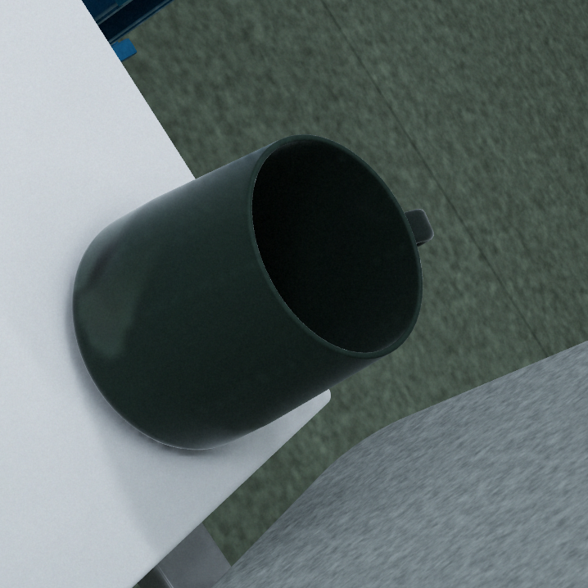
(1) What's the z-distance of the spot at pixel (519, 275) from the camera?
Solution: approximately 207.9 cm
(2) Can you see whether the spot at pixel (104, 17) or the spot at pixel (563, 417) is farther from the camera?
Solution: the spot at pixel (104, 17)
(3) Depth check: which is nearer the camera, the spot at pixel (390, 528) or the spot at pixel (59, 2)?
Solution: the spot at pixel (390, 528)
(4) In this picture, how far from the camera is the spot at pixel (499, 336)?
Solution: approximately 201.0 cm
